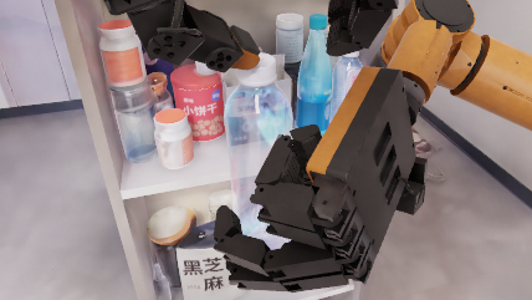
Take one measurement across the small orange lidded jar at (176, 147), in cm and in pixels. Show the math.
Real size ~ 5.6 cm
Opposite edges: (157, 151), (192, 144)
Size in the image = sqrt((192 - 157)**2 + (151 - 144)**2) = 36 px
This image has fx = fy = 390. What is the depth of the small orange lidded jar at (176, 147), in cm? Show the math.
Depth = focal length * real size / size in the image = 390 * 5.6 / 36 = 60.7 cm
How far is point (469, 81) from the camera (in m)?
0.487
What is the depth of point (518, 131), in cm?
184.3
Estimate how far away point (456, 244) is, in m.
1.622
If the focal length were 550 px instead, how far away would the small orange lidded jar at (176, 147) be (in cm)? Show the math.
Depth = focal length * real size / size in the image = 550 * 5.6 / 36 = 85.6 cm
